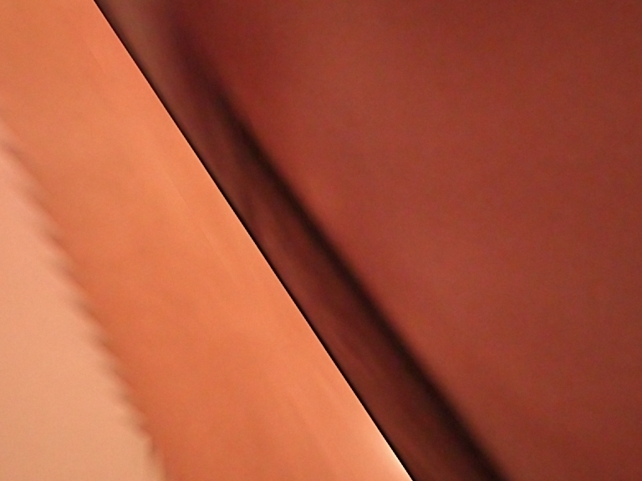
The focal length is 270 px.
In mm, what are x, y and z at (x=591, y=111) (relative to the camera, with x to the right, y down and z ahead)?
(111, -53, 112)

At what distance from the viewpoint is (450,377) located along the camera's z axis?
33.3cm

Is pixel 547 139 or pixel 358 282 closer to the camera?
pixel 547 139

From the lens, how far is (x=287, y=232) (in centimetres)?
62.3

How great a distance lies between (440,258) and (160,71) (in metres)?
1.11

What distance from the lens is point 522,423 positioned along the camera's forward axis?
259 millimetres

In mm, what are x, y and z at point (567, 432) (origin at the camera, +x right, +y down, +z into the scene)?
(195, 153, 217)

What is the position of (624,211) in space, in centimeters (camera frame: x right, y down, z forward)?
(13.3, -1.3, 12.0)

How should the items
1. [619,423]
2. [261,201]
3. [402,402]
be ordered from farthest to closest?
[261,201] > [402,402] > [619,423]

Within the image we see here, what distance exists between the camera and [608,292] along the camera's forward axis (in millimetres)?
142

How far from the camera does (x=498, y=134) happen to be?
0.15 m

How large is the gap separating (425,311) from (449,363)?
0.07m

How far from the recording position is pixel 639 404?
0.16m

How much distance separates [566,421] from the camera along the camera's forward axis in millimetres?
212

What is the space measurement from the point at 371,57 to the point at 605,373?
0.25 meters

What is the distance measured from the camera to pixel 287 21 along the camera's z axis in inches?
9.50

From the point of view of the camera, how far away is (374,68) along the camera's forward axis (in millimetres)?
191

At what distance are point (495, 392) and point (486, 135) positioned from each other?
254 mm

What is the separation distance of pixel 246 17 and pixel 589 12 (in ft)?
1.01

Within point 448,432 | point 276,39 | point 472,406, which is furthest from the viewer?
point 448,432

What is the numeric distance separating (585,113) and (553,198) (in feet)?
0.14

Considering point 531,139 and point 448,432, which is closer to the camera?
point 531,139

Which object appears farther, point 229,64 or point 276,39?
point 229,64
